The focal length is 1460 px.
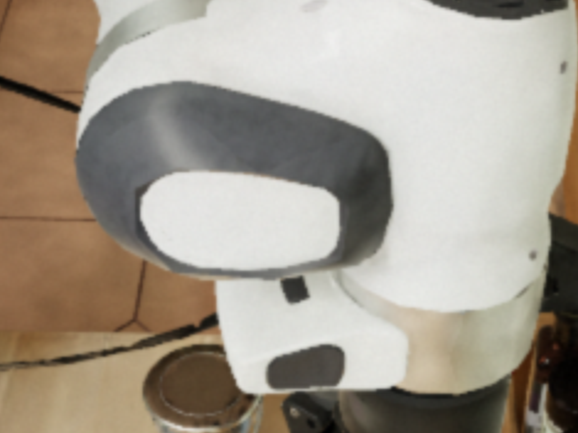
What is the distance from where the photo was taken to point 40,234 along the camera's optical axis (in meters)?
2.54

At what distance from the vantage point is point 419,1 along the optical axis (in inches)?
18.62

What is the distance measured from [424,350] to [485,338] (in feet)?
0.08

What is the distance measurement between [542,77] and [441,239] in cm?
7.2

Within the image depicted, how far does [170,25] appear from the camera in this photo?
51.3 cm

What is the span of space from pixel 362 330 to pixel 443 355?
0.03 m

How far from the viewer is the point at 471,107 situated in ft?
1.59

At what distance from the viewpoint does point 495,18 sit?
474 millimetres

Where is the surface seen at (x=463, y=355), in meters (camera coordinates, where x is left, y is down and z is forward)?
(-0.068, 0.054, 0.561)

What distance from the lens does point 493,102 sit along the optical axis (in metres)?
0.49

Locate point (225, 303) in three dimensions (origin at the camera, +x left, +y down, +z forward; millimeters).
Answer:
(25, 35, 587)

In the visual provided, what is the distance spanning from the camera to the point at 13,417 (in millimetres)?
1030

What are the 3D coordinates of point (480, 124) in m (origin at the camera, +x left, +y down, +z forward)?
(-0.064, -0.031, 0.490)

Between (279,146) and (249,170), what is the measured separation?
13 millimetres

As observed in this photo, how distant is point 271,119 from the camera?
0.49 meters

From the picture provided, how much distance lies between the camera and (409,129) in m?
0.49
